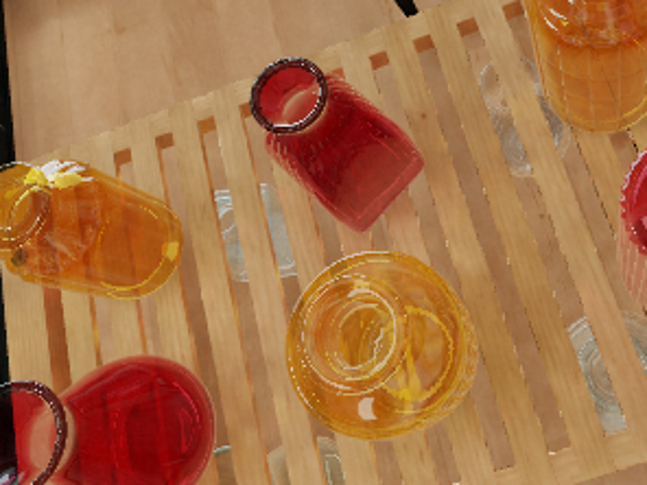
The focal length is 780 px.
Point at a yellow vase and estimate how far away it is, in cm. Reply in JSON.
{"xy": [385, 309], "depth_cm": 27.9}
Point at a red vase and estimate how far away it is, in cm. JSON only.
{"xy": [167, 418], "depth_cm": 33.8}
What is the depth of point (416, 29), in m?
0.432
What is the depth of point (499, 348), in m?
0.367
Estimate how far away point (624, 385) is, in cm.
35.0
